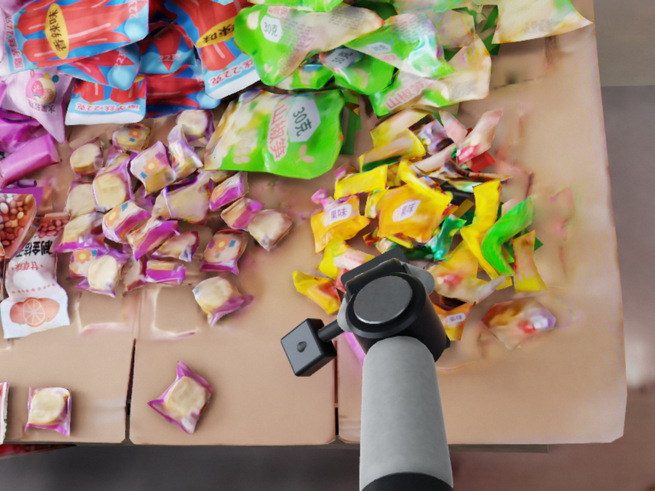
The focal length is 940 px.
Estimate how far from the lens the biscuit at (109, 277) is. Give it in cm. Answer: Looking through the camera, the biscuit at (109, 277) is about 101.2 centimeters away.
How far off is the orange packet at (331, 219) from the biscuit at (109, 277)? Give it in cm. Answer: A string stretched from the biscuit at (109, 277) to the orange packet at (331, 219) would measure 24.9 centimeters.
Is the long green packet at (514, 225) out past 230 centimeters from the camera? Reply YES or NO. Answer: NO
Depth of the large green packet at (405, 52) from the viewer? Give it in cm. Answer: From the viewpoint of this photo, the large green packet at (405, 52) is 102.5 centimeters away.
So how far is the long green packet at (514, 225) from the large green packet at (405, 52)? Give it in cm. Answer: distance from the long green packet at (514, 225) to the large green packet at (405, 52) is roughly 23.2 centimeters
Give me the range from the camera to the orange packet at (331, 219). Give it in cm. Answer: In camera coordinates, the orange packet at (331, 219) has a depth of 100.6 centimeters.
